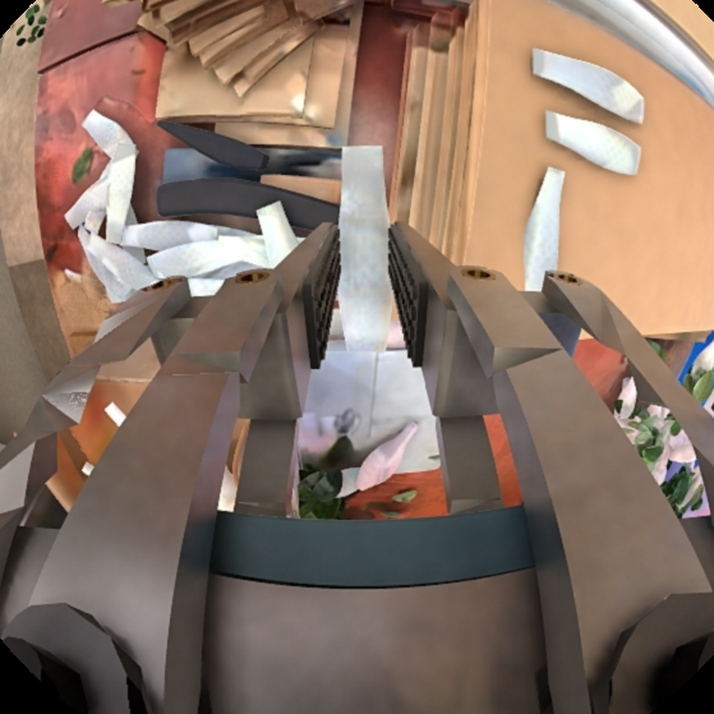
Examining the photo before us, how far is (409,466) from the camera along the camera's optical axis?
0.365 meters

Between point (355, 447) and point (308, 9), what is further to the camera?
point (355, 447)

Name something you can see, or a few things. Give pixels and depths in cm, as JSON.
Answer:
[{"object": "white strip", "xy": [369, 221], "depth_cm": 11.7}]

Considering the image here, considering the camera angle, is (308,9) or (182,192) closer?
(308,9)

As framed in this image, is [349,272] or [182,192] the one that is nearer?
[349,272]

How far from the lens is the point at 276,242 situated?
0.197 metres

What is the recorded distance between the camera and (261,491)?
4.7cm

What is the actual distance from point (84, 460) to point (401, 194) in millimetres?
307

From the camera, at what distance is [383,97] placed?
0.598 ft

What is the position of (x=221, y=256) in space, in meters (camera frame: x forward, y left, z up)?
(0.211, 0.097, 0.071)

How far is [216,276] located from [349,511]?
0.374 m

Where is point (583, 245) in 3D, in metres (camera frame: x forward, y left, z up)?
(0.149, -0.132, 0.063)

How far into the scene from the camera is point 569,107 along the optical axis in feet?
0.363

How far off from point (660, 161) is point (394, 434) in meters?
0.342

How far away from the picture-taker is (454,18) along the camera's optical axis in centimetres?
11.2

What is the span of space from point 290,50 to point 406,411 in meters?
0.323

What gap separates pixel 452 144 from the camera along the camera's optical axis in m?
0.150

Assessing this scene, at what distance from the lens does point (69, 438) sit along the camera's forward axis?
0.552ft
